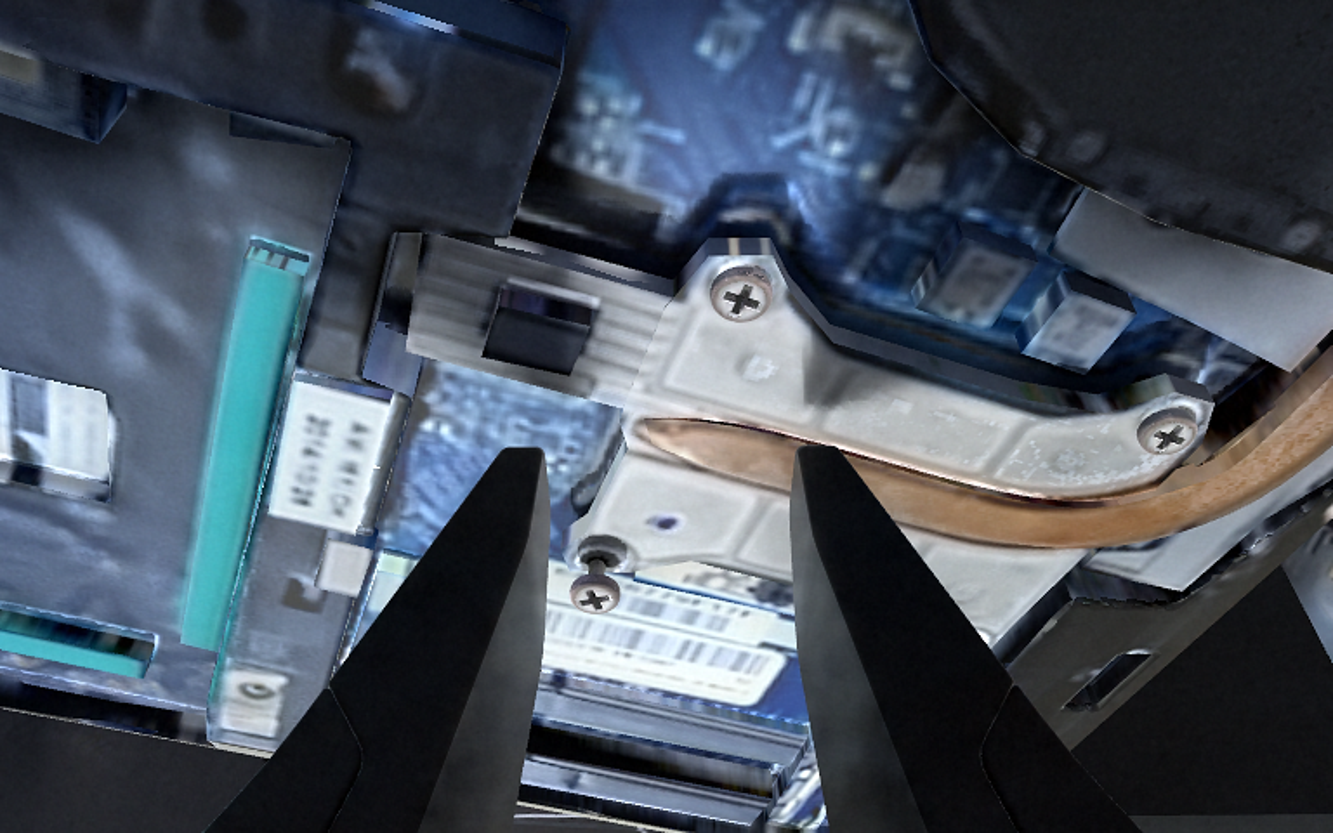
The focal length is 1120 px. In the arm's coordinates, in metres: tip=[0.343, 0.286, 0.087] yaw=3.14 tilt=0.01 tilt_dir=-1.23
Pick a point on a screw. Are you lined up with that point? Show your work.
Screw: at (731, 302)
Spot straight below the gripper: (670, 416)
Offset right in the image ≈ 0.006 m
Offset up in the image ≈ 0.017 m
Image right, in the arm's axes = (cos(yaw), sin(yaw)) = (cos(3.14), sin(3.14)) = (-1.000, 0.002)
Image up, in the arm's axes = (-sin(yaw), cos(yaw)) = (-0.002, -1.000)
Move = offset right × image right + offset up × image up = 0.006 × (-1.000, 0.002) + 0.017 × (-0.002, -1.000) = (-0.006, -0.017) m
Target = tip + move = (0.343, 0.286) + (-0.006, -0.017) = (0.337, 0.269) m
Length of the move = √((-0.006)² + (-0.017)²) = 0.018 m
Lined up (within 0.02 m)? 0.018 < 0.02, so yes
